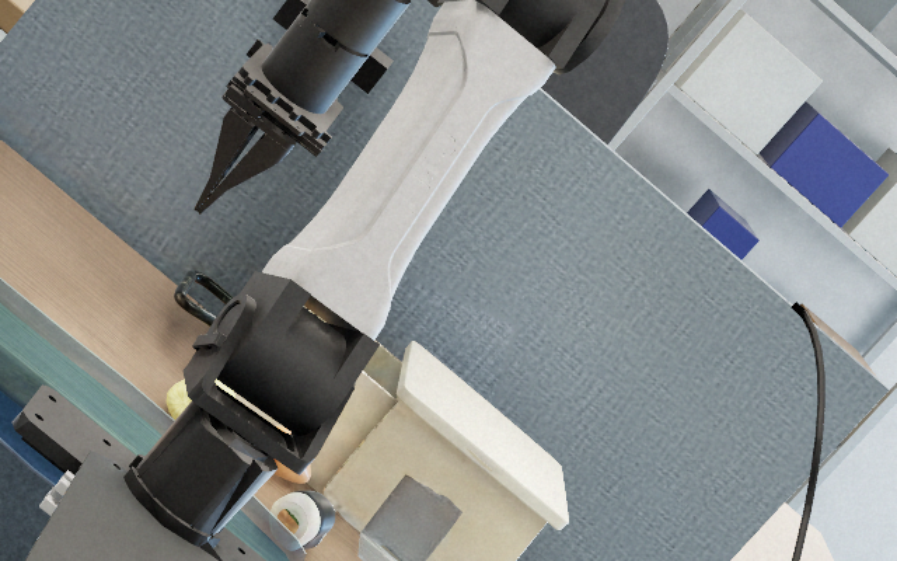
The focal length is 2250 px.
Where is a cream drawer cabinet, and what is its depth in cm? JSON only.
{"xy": [460, 469], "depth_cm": 156.1}
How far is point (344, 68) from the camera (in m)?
1.576
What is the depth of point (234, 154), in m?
1.578
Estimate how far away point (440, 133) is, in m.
1.276
